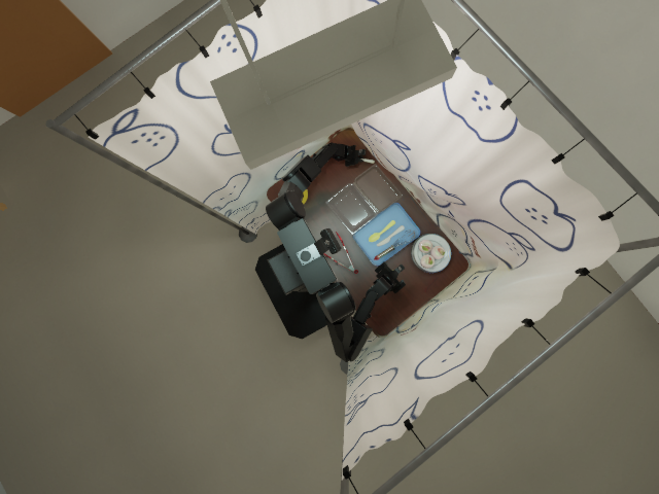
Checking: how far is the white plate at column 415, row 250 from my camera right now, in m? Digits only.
2.017

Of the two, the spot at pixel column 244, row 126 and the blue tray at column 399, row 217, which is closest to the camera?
spot at pixel column 244, row 126

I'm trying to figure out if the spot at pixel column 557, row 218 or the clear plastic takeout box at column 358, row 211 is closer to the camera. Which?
spot at pixel column 557, row 218

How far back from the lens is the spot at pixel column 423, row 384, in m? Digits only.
1.010

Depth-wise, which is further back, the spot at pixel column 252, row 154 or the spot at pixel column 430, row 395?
spot at pixel column 430, row 395

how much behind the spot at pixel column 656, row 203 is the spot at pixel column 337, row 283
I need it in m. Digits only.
0.565

